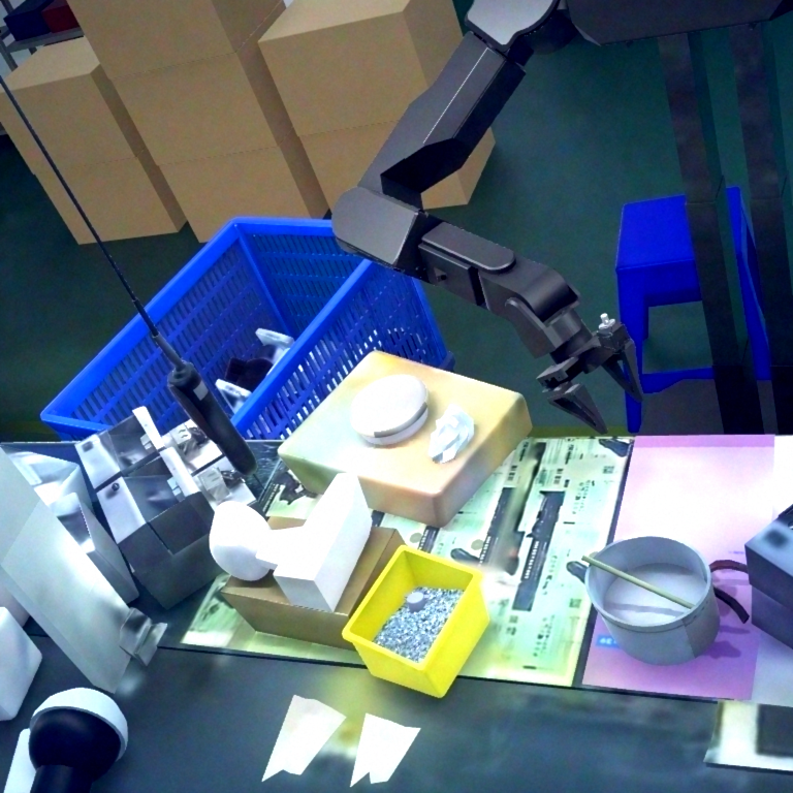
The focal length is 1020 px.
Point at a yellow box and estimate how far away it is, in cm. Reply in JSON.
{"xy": [438, 571], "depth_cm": 125.1}
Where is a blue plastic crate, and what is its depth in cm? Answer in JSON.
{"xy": [381, 286], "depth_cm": 212.5}
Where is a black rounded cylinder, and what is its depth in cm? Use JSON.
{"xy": [199, 392], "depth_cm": 139.5}
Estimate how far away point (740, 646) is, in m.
1.113
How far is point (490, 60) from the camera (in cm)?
132.2
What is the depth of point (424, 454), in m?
1.392
